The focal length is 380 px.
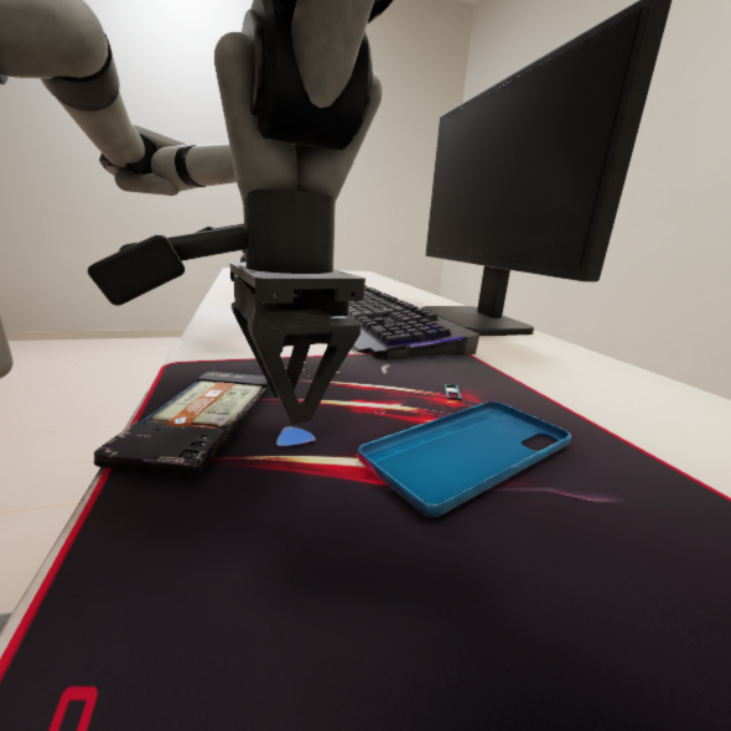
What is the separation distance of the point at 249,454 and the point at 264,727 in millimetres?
166

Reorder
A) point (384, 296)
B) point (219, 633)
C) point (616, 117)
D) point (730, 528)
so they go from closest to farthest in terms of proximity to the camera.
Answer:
point (219, 633) < point (730, 528) < point (616, 117) < point (384, 296)

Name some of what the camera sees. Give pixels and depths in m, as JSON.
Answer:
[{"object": "blue phone back cover", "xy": [436, 462], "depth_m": 0.270}, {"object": "black phone", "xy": [206, 395], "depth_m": 0.335}, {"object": "desktop monitor", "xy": [542, 192], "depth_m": 0.568}]

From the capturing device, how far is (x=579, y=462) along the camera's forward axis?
0.937 feet

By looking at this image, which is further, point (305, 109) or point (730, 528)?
point (730, 528)

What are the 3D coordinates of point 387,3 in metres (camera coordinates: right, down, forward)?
(0.009, -0.159, 0.168)

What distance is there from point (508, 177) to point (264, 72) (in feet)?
1.89

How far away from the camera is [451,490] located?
24.1 cm

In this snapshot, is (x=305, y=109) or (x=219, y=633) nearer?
(x=219, y=633)

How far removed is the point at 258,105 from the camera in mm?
180

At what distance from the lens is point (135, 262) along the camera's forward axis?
0.19 meters

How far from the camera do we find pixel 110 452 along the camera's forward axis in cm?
24.5

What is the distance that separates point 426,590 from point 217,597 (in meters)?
0.09

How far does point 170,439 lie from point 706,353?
2.03 m

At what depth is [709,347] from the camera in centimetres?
157.1

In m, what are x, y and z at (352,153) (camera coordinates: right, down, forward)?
(-0.008, -0.122, 0.219)

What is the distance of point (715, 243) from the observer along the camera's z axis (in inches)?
60.58

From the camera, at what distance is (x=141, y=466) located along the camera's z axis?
0.791ft
